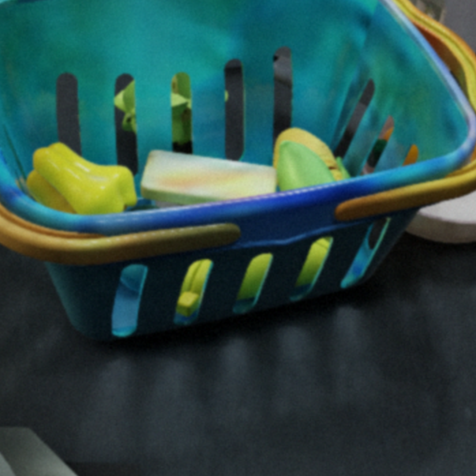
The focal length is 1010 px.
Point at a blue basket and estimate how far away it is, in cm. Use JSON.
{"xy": [7, 122], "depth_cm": 53.5}
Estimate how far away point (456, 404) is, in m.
0.547
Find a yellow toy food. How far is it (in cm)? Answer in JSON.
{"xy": [86, 182], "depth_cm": 53.2}
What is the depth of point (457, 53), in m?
0.566
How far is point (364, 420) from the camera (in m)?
0.529
